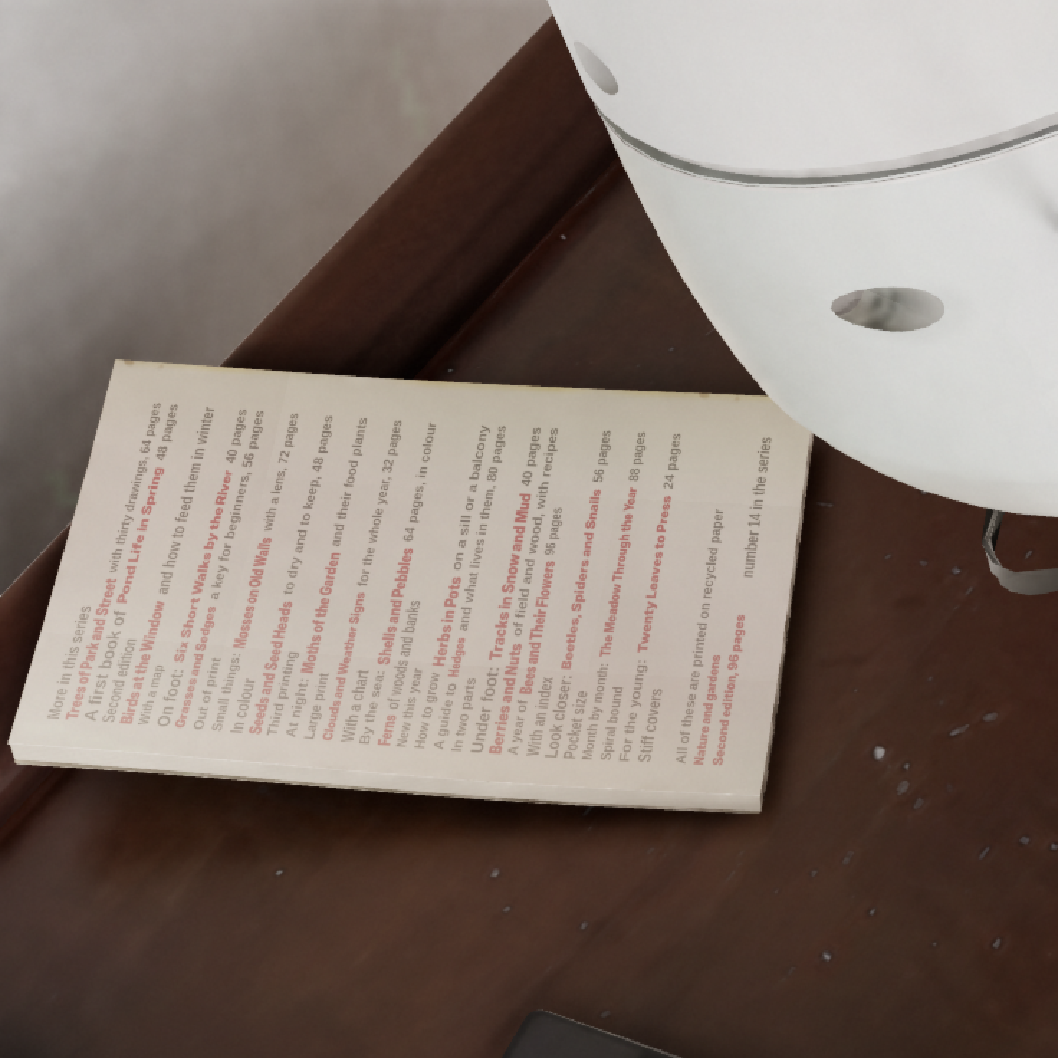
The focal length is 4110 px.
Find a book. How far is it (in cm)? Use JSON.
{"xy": [581, 525], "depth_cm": 104.8}
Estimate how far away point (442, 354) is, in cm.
112.1
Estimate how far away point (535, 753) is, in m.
1.006
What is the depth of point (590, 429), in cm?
106.6
